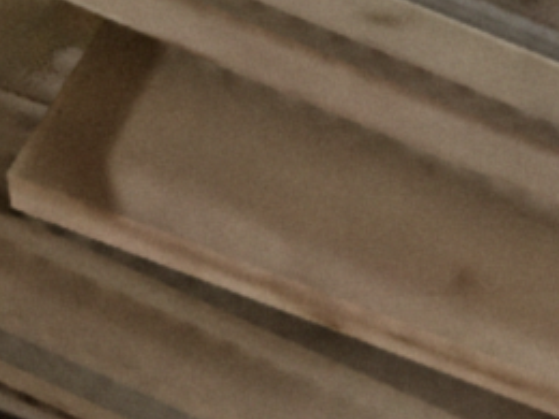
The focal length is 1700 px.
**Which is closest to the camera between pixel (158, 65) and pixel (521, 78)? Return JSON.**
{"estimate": "pixel (521, 78)"}

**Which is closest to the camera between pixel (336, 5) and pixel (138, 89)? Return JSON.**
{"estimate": "pixel (336, 5)"}

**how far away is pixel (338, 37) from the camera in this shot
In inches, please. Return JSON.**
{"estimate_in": 13.0}

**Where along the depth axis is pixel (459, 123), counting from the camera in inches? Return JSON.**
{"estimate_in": 13.0}

